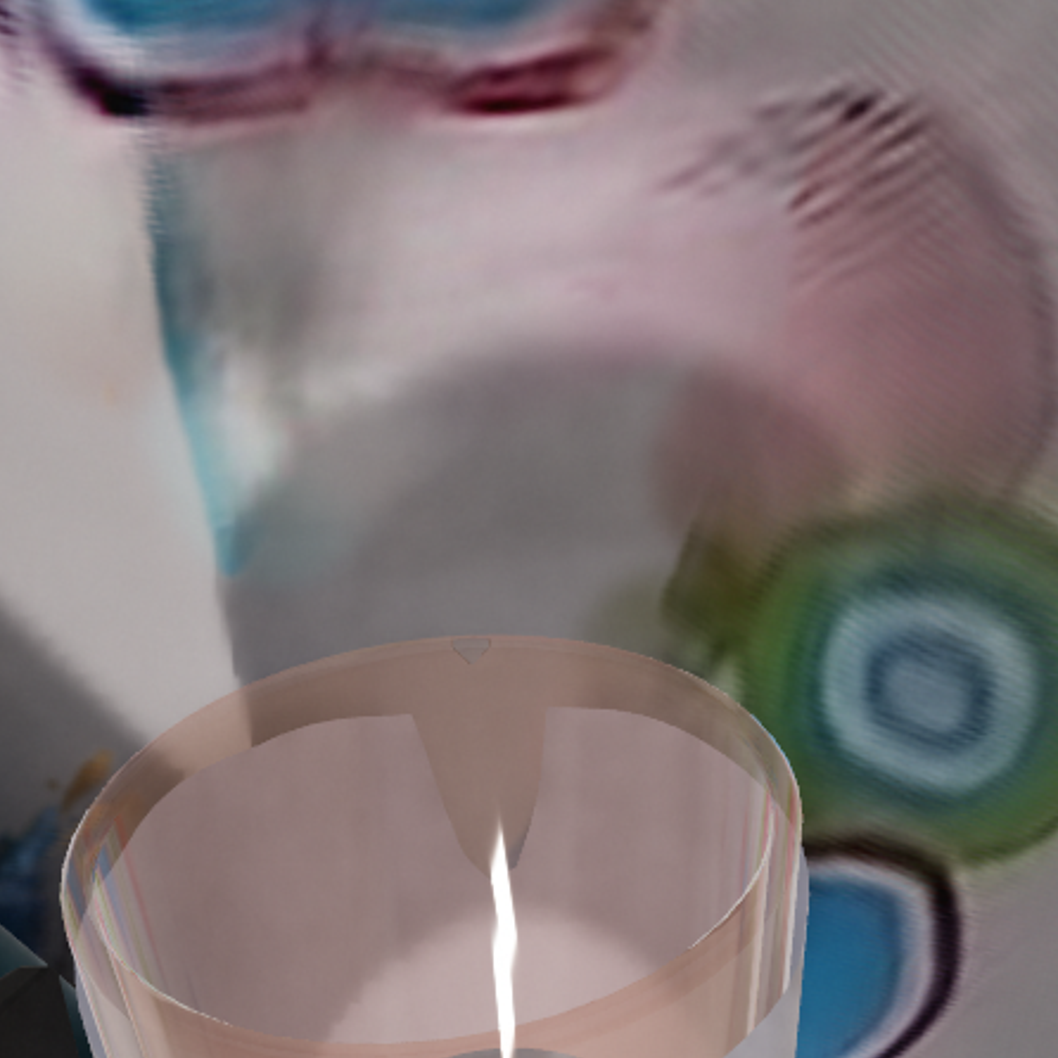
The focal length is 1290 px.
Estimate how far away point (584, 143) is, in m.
0.14
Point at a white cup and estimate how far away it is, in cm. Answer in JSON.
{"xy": [404, 971], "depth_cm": 16.7}
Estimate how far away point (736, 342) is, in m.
0.14
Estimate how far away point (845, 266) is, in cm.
14.0
